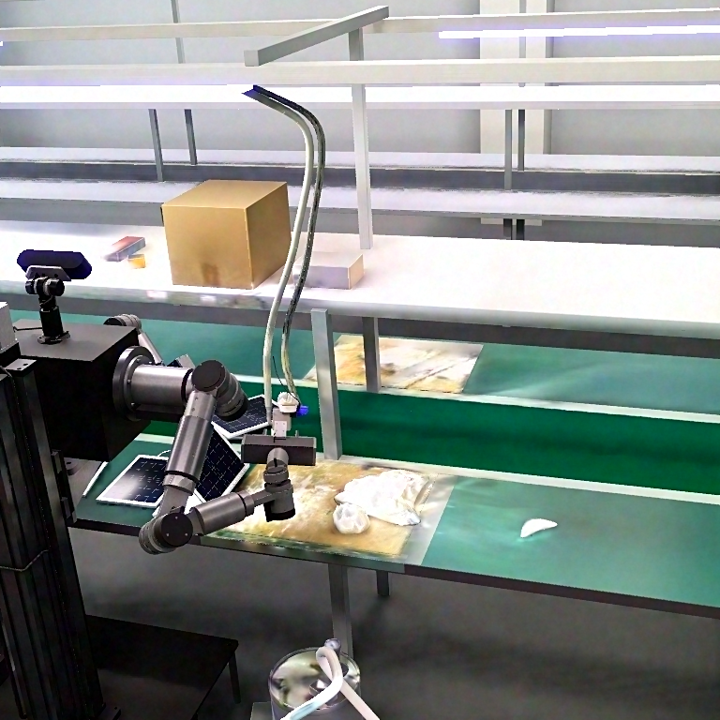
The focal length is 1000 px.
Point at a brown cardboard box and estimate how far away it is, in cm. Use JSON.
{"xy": [211, 242], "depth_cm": 244.2}
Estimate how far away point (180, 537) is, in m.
1.77
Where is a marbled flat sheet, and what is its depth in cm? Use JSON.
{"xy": [420, 355], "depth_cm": 310.2}
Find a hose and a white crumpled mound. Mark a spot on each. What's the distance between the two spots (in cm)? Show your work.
Hose: at (305, 128), depth ≈ 207.3 cm
White crumpled mound: at (394, 502), depth ≈ 229.4 cm
Gap across the image ≈ 83.1 cm
Depth gap = 229.4 - 207.3 = 22.1 cm
Straight-line distance = √(gap across the image² + depth gap²) = √(83.1² + 22.1²) = 86.0 cm
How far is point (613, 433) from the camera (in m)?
2.59
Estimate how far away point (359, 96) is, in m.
2.55
